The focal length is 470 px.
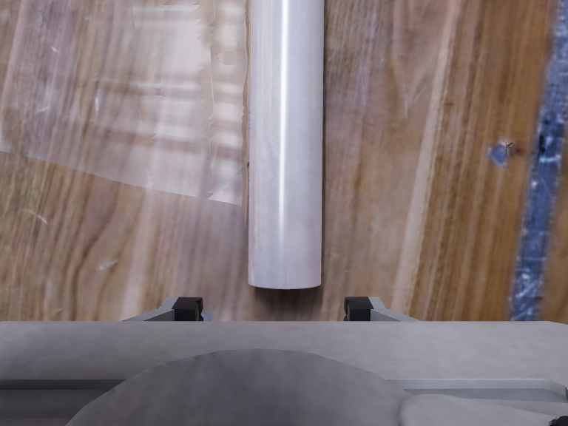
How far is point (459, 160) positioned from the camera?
316 mm

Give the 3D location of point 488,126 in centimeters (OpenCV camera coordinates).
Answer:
(13.6, -5.8, 31.6)

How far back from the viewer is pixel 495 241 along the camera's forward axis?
31.6 cm

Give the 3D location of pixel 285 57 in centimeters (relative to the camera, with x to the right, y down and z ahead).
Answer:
(0.1, -8.9, 27.1)

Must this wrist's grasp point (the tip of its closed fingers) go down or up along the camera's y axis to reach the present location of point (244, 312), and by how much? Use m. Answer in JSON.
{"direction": "down", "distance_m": 0.023}

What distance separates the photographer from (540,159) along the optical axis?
1.038 feet

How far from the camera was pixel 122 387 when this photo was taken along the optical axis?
0.243 ft

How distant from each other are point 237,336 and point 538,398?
0.079 metres

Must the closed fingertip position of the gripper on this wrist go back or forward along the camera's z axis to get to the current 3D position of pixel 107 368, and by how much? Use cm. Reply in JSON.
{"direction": "back", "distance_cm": 8.4}

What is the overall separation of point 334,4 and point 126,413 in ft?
1.003

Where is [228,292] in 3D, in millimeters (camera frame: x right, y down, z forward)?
(-37, 53, 315)

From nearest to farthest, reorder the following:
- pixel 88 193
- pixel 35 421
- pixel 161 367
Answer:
pixel 161 367 → pixel 35 421 → pixel 88 193

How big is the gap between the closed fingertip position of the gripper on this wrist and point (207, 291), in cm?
11.9

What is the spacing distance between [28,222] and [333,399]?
0.307 meters

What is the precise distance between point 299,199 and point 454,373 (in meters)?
0.163

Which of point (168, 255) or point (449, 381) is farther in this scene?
point (168, 255)

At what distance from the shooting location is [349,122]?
31.6 centimetres

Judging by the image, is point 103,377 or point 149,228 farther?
point 149,228

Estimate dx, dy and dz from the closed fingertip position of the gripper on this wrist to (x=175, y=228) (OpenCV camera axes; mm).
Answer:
(-67, -33, 109)

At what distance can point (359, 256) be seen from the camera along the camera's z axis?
316 mm

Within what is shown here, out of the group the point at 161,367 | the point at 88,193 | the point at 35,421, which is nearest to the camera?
the point at 161,367

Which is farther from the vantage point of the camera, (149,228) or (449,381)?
(149,228)

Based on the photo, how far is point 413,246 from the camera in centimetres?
31.6

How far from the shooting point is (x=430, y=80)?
1.036 ft

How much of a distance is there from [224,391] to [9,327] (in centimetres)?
11.3

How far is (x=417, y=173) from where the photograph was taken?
1.036 feet
